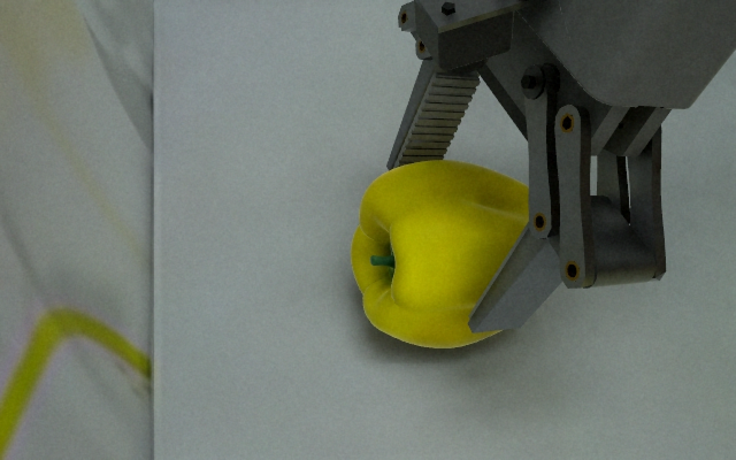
How far does the camera sit from the surface at 192,422 (m)?
0.294 metres.
What's the z-distance of the surface at 467,131 from the camera (m)?
0.412 metres.
Quick one: depth of the surface at 733,449 (m)?
0.294 metres.
The surface at 496,303 vs the surface at 389,338, which is nearer the lens?
The surface at 496,303.
